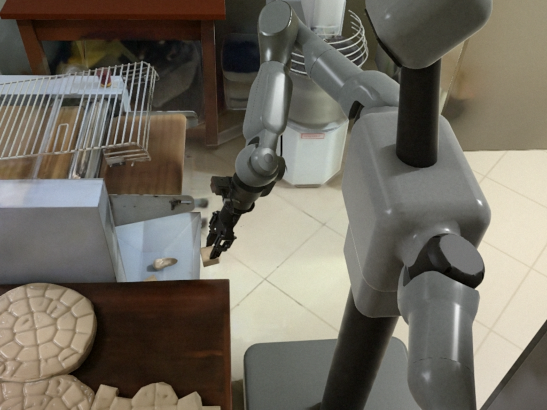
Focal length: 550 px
Which of pixel <412, 264> or pixel <9, 6> is the shorter distance from the camera?
pixel <412, 264>
Pixel <366, 80> is how far from the camera, in cm?
114
If I drew a straight line from pixel <297, 175> to pixel <9, 6>, how long would it be, in cm?
152
Looking at this photo, what's the depth of pixel <297, 175>, in cm?
280
is pixel <400, 58> closer than 190 cm to the camera
Return a boolean.
True
camera to pixel <101, 378> distance pls
(in cm)
121
depth from camera for pixel <206, 299>
(in cm)
136
